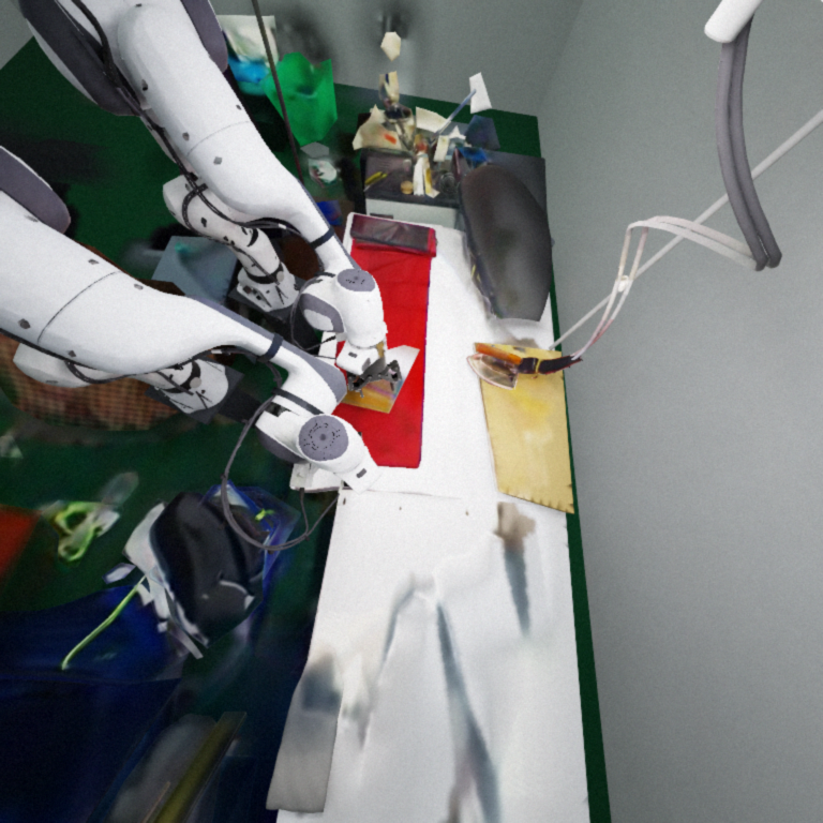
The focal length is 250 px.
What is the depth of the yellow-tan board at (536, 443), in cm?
86.7
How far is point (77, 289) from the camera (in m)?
0.235
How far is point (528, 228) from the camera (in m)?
0.878
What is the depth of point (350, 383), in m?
0.668
